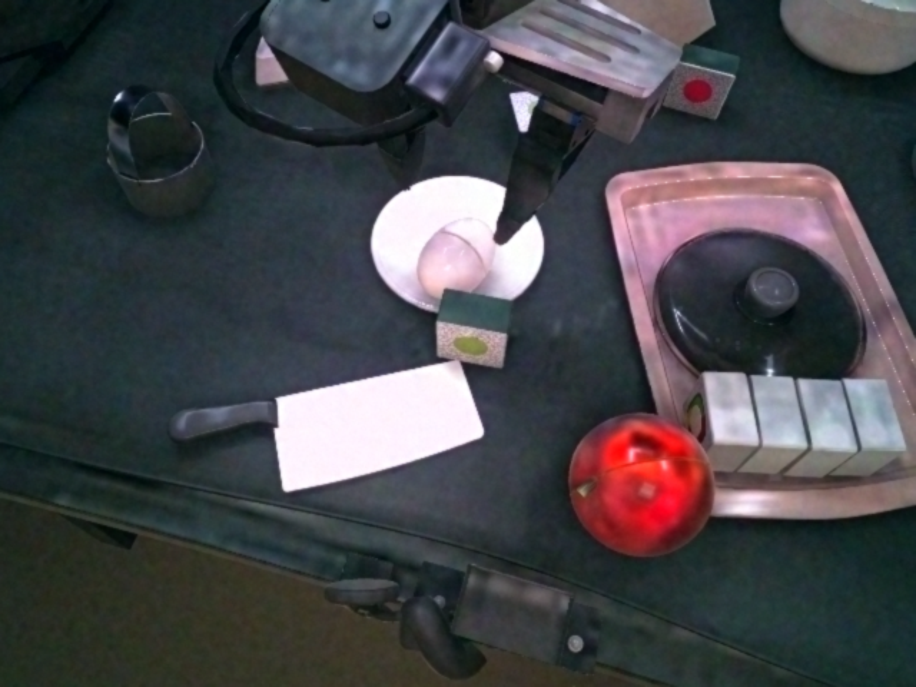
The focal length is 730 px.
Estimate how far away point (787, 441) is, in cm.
33.4
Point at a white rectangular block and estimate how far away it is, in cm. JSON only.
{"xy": [823, 448], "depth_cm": 33.3}
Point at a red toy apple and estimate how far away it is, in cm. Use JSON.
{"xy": [633, 434], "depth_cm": 31.1}
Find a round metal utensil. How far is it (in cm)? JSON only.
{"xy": [176, 130], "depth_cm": 44.9}
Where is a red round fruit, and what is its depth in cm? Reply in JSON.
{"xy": [647, 513], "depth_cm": 29.9}
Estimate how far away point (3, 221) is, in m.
0.43
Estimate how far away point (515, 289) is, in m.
0.41
